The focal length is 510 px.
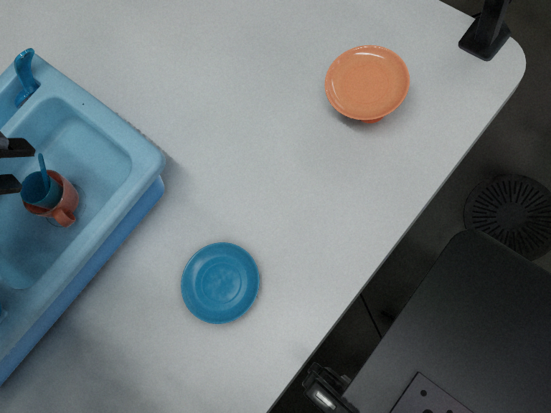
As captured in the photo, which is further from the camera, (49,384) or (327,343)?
(327,343)

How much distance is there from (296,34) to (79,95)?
0.300 metres

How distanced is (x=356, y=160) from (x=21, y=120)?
0.419 meters

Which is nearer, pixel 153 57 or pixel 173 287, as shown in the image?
pixel 173 287

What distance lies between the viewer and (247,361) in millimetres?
596

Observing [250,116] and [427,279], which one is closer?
[427,279]

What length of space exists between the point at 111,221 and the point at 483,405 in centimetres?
41.5

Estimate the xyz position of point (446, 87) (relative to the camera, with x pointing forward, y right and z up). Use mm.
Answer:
(647, 216, 151)

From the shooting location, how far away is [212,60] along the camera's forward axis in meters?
0.723

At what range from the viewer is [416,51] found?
669mm

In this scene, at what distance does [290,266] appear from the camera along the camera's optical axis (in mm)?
619

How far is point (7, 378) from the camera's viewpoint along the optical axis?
64.5 cm

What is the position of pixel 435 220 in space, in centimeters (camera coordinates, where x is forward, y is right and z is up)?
(125.3, 39.1, -3.4)

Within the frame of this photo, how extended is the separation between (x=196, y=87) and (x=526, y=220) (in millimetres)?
884

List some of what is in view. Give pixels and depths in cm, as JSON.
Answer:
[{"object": "blue utensil", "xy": [29, 82], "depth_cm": 64.9}, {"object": "blue plate", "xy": [207, 285], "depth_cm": 62.7}, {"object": "orange dish", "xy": [361, 70], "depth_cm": 61.3}]

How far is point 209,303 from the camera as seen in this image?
620 mm

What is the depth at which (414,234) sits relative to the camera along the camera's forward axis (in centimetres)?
125.3

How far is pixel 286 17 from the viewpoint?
0.721 m
